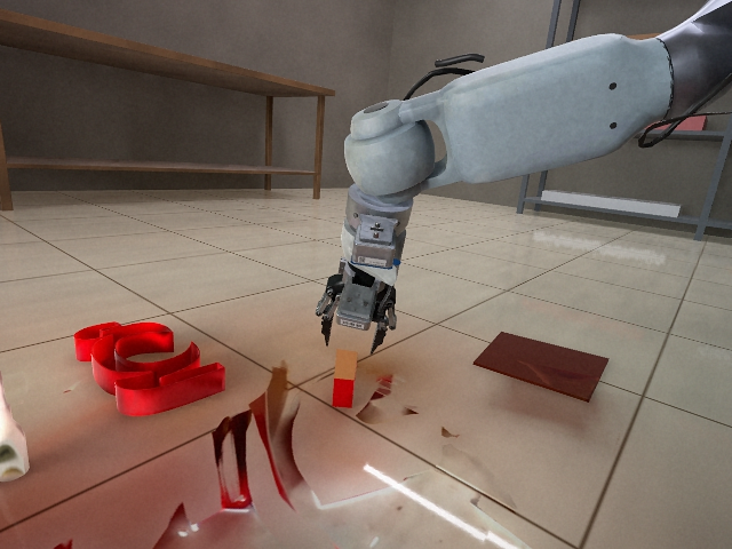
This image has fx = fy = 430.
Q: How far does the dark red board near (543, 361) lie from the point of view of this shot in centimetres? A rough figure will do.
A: 83 cm.
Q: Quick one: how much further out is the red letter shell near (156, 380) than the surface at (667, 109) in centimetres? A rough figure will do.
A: 25 cm.
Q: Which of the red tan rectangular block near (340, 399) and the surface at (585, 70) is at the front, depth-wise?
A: The surface at (585, 70).
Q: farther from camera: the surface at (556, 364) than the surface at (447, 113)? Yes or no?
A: Yes.
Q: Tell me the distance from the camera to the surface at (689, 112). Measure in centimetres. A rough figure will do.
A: 35 cm.
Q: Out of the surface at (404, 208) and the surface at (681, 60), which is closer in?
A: The surface at (681, 60).
